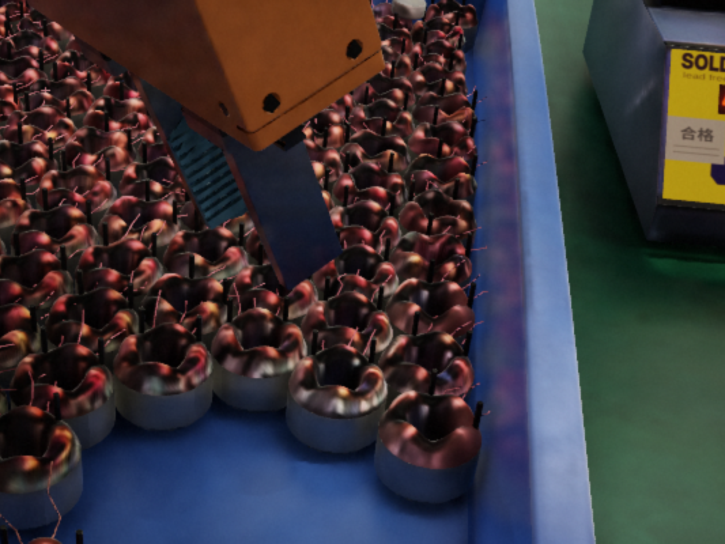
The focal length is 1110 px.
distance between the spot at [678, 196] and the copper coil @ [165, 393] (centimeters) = 26.9
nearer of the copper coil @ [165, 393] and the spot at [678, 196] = copper coil @ [165, 393]
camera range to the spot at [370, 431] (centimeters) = 39.3
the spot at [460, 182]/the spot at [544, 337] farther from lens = spot at [460, 182]
